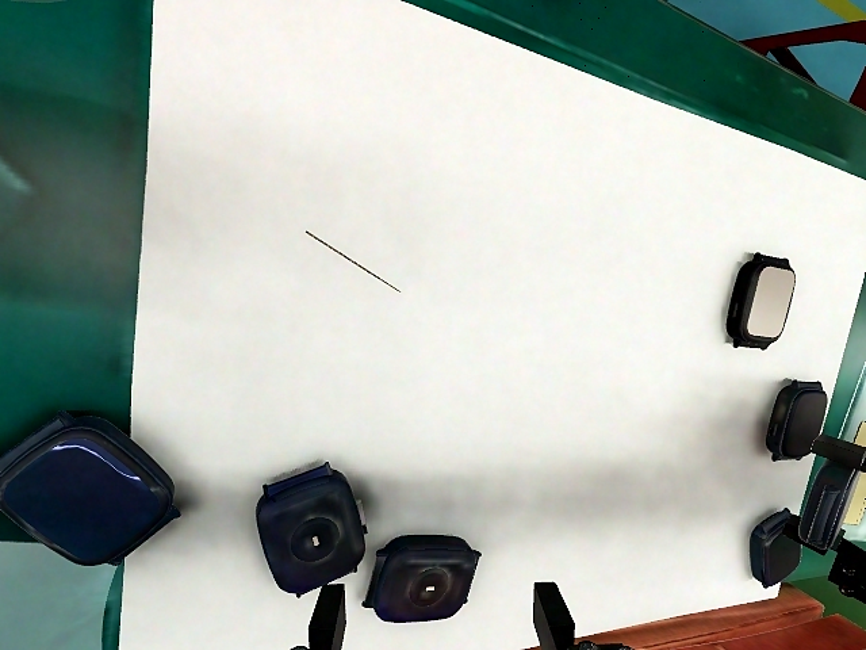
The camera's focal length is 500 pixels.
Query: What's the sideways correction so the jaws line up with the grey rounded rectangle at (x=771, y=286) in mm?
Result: right: 203
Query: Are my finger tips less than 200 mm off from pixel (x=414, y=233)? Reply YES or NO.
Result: YES
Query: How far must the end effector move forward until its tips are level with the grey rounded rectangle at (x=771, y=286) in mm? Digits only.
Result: 140
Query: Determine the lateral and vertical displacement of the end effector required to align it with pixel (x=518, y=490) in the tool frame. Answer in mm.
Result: right: 48, down: 14
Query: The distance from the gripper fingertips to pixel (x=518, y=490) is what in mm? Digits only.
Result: 114
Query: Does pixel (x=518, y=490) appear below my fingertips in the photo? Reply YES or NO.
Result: NO
